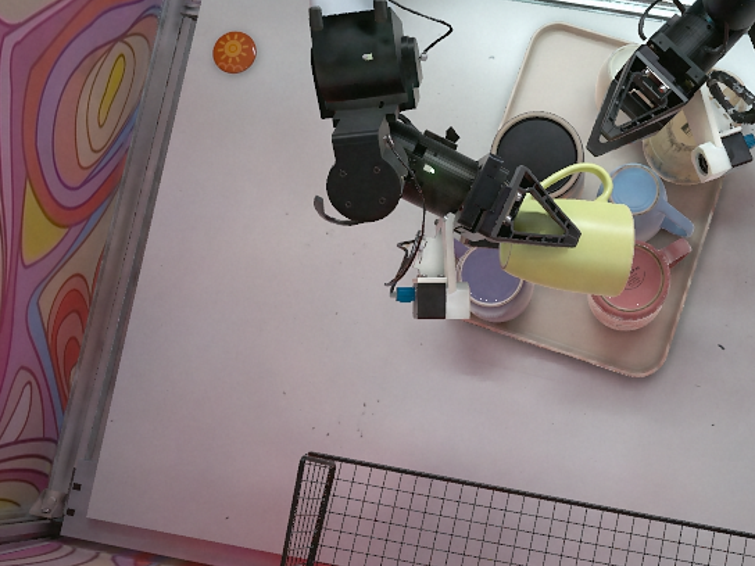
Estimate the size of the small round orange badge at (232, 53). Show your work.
True span ≈ 5.3 cm
Edge pixels: (219, 67), (249, 37)
Apparent span = sqrt((249 - 219)^2 + (67 - 37)^2) = 42 px
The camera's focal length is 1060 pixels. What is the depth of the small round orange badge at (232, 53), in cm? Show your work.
Distance = focal length * true span / apparent span = 1060 * 5.3 / 42 = 133.8 cm
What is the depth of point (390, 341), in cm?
124.2
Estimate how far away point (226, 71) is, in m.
1.298
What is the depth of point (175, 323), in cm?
125.8
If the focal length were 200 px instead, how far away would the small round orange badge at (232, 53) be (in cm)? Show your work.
Distance = focal length * true span / apparent span = 200 * 5.3 / 42 = 25.2 cm
